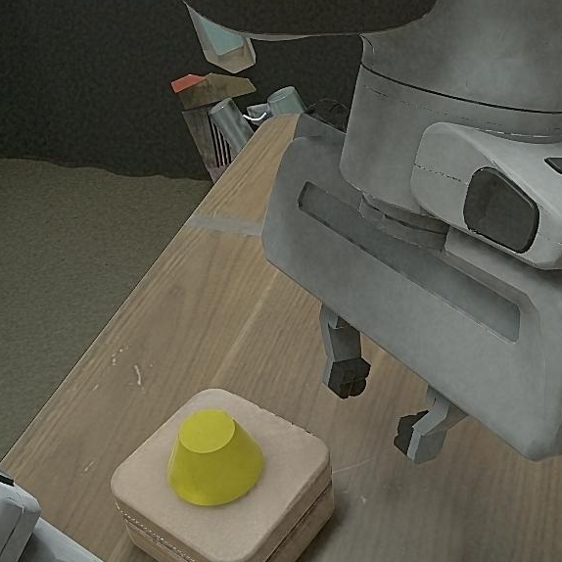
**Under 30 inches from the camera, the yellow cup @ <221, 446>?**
yes

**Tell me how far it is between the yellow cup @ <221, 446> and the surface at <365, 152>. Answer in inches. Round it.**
7

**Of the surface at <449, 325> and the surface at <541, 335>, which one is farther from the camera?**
surface at <449, 325>

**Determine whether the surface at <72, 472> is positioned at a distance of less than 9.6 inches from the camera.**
no

